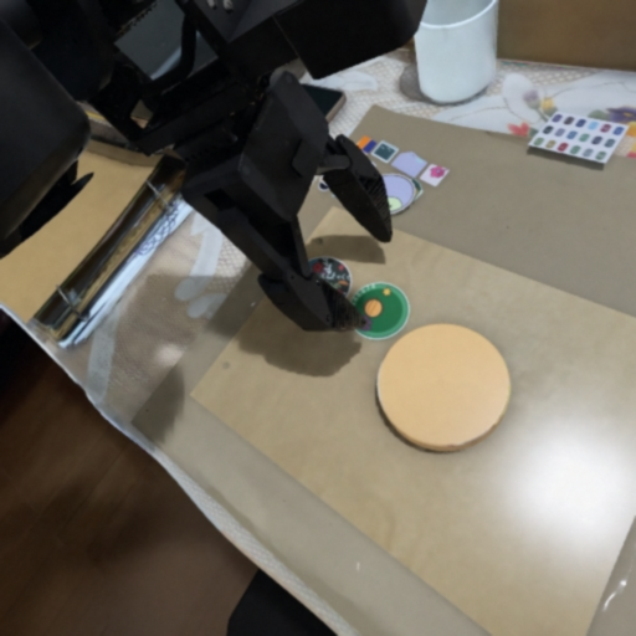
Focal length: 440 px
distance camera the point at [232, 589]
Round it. 104 cm
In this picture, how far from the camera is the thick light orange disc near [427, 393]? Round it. 32 cm
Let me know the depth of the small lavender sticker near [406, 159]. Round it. 45 cm
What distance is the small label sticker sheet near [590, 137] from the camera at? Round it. 39 cm
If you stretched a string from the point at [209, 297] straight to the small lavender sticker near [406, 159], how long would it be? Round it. 24 cm
